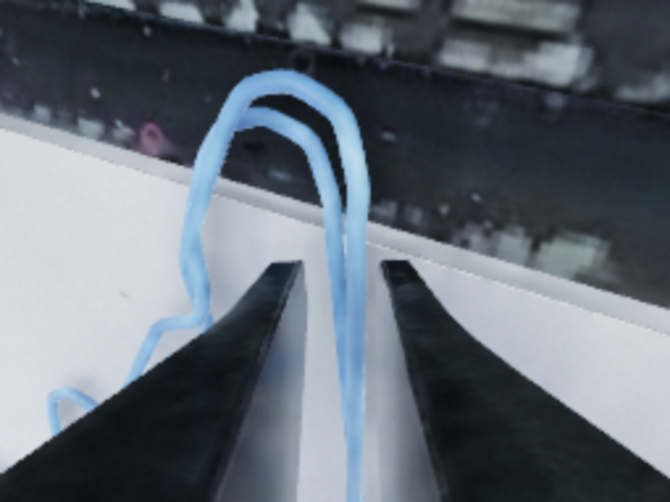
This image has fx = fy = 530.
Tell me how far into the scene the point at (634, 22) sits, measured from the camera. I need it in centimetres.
8.4 centimetres
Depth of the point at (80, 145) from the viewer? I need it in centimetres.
16.6 centimetres
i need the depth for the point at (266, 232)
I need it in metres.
0.140 metres
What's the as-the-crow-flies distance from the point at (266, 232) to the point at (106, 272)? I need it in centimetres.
6.7 centimetres
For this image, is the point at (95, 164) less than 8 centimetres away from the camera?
No
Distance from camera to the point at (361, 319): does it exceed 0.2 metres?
No
